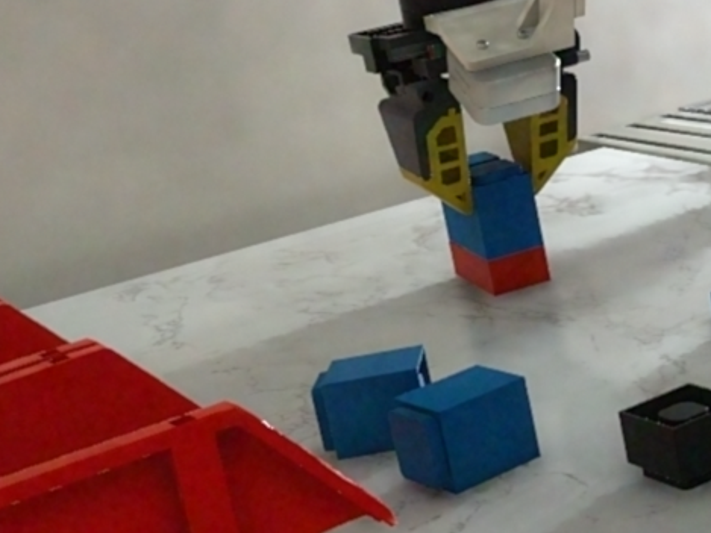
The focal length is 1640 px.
Of the two, the blue toy brick at x=511, y=226 and the black small toy brick at x=707, y=442, which one is farther back?
a) the black small toy brick
b) the blue toy brick
b
Need the closer of the point at x=206, y=150 and the red container at x=106, y=486 to the camera.
a) the red container at x=106, y=486
b) the point at x=206, y=150
a
Is distance camera to the point at x=190, y=323 smaller than 52 cm?
a) No
b) Yes
a
Please tell me whether the point at x=155, y=395 or the point at x=149, y=205 is farther from the camera.
a) the point at x=155, y=395
b) the point at x=149, y=205
b
Need to know how much deeper the point at x=685, y=3 is than the point at x=440, y=433.
a) 17 cm
b) 66 cm
c) 9 cm
d) 34 cm
b
How far off is the point at x=170, y=300 from whoever took this picture?
a) 56 cm
b) 32 cm
c) 98 cm
d) 18 cm
c
how far is the blue toy brick at x=511, y=226 from the black small toy brick at x=707, y=442 in real life
a) 55 cm
b) 30 cm
b
Now find how far the red container at x=106, y=486 is from the point at x=155, y=395.
a) 24 cm
b) 6 cm
c) 3 cm
d) 12 cm
d
